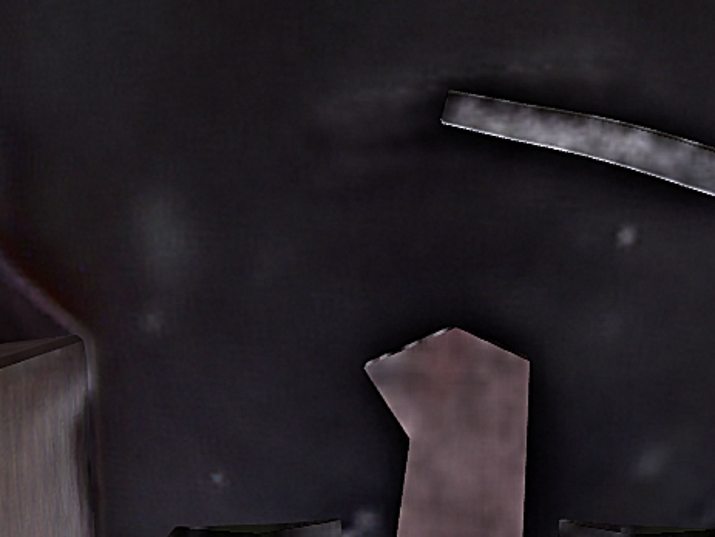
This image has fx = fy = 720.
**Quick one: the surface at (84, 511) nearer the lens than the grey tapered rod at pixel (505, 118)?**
no

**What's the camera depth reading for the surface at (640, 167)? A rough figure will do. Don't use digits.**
sixteen centimetres

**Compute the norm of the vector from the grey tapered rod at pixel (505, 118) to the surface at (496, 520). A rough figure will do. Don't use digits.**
eleven centimetres

